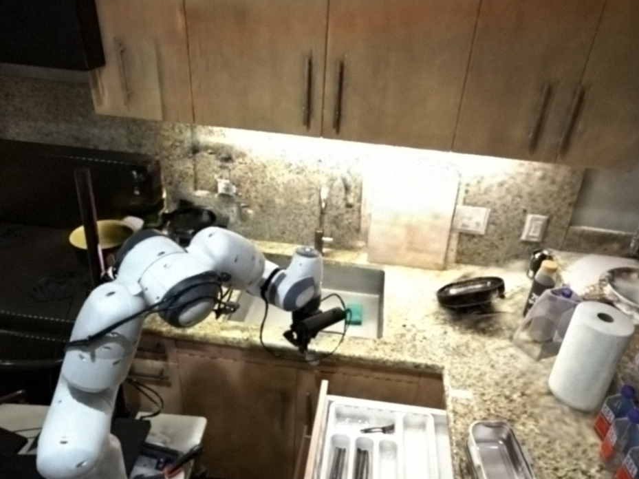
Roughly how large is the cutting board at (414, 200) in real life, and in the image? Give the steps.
Physical size ≈ 41.6 cm
Opposite edges: (407, 266), (419, 165)
Apparent size = √((419 − 407)² + (266 − 165)²) = 102 px
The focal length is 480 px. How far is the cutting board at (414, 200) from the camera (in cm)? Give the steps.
Depth = focal length × physical size / apparent size = 480 × 41.6 / 102 = 195.8 cm
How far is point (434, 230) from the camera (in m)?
1.907
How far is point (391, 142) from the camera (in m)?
1.490
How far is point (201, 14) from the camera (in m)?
1.351
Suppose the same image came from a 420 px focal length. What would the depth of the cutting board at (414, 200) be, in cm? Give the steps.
Depth = focal length × physical size / apparent size = 420 × 41.6 / 102 = 171.3 cm
